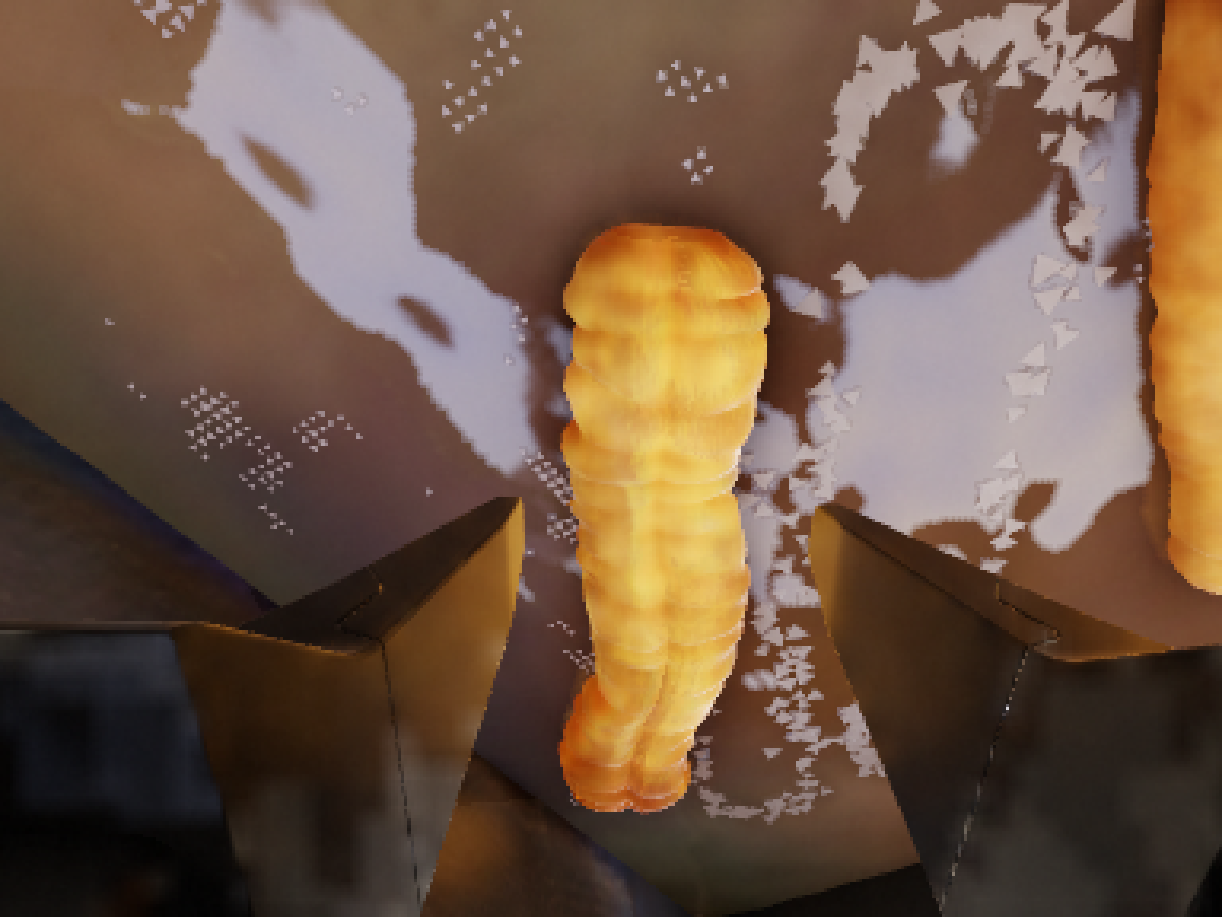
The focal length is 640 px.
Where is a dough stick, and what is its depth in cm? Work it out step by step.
Position in the image: (638, 517)
Opposite edges: (576, 516), (740, 519)
Size in pixels = √((740 - 576)² + (519 - 516)²) = 164 px
Physical size ≈ 4.2 cm
Depth = focal length · physical size / size in pixels = 640 · 4.2 / 164 = 16.4 cm
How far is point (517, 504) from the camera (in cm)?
10.2
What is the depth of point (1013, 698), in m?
0.062
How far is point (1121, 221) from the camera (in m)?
0.130
